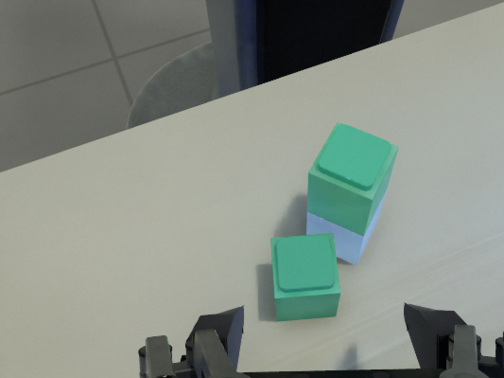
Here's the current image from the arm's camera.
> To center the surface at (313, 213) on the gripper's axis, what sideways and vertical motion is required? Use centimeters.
To line the gripper up with the surface at (313, 213) in its own frame, it should move 0.2 cm to the left and 3.3 cm up.
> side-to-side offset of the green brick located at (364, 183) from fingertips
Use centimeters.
Roughly 1.9 cm to the right for the green brick located at (364, 183).
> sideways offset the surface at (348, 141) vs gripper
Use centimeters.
That's 1.3 cm to the right.
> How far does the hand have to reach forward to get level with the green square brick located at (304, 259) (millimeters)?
Something like 32 mm.
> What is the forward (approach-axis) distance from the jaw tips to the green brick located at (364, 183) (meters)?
That'd be 0.011 m.
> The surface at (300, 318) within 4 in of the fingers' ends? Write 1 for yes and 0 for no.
1
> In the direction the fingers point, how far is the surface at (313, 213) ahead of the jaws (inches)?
Roughly 1.9 in ahead of the tips.
